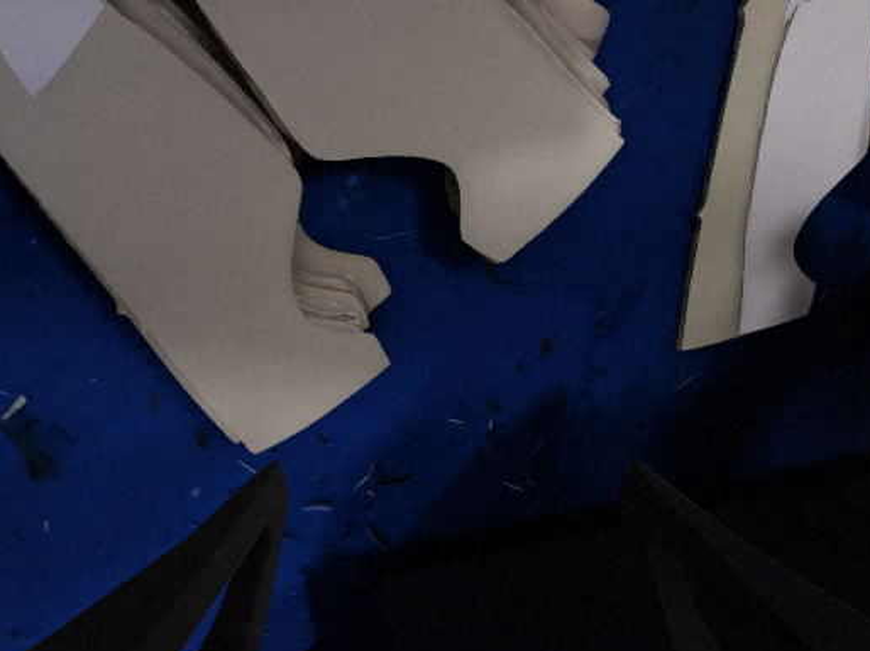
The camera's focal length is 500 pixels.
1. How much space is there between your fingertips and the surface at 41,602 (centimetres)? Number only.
33.8
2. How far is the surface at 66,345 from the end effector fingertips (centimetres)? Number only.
22.7
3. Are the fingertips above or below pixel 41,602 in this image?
Above.
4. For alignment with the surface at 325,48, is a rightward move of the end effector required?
No.
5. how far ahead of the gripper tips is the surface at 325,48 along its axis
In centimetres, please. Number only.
14.5
